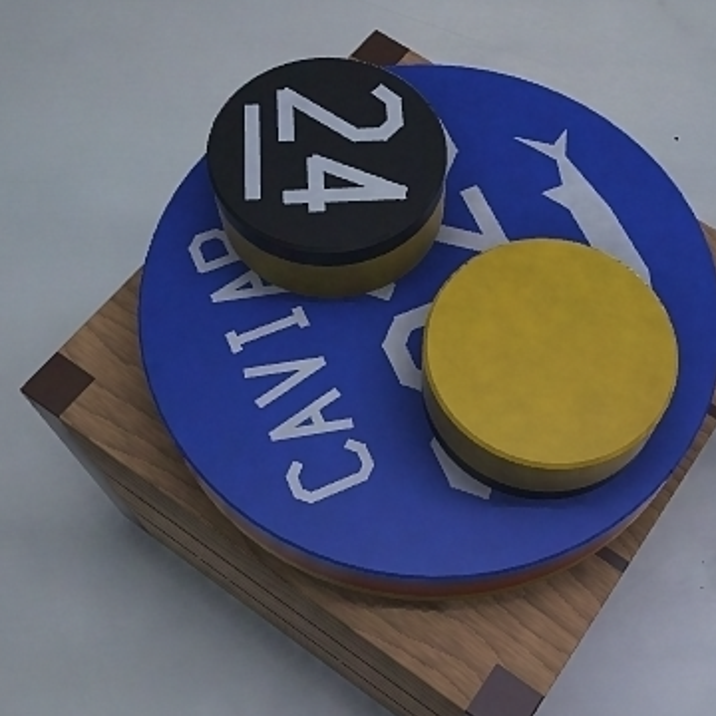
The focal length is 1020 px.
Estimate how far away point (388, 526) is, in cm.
20.2
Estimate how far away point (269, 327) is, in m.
0.218
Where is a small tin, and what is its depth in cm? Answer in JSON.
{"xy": [551, 412], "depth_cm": 19.3}
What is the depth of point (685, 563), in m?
0.324
